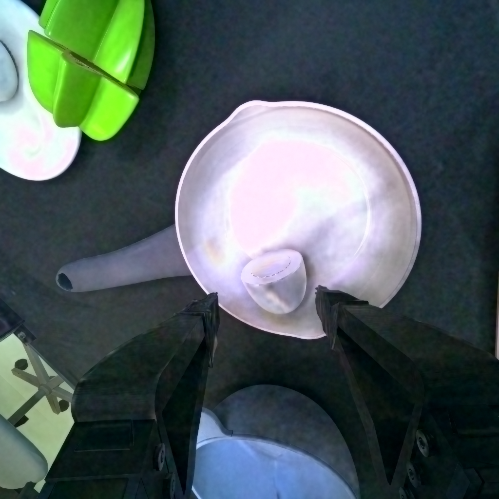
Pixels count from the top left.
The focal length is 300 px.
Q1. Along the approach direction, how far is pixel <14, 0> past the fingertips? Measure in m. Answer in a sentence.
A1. The axial distance from the jaws to pixel <14, 0> is 0.070 m.

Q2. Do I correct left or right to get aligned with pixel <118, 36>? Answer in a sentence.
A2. Relative to the end effector, pixel <118, 36> falls on the left.

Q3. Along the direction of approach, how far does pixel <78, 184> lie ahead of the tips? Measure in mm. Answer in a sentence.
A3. Along where the gripper points, the separation between its tips and pixel <78, 184> is 77 mm.

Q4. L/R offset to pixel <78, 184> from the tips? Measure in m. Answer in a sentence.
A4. The side offset from the fingertips to pixel <78, 184> works out to 0.126 m left.

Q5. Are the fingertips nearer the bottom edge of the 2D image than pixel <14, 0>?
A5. Yes.

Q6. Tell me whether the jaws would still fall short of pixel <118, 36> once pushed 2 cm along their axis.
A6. Yes.

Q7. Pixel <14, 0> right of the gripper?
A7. No.

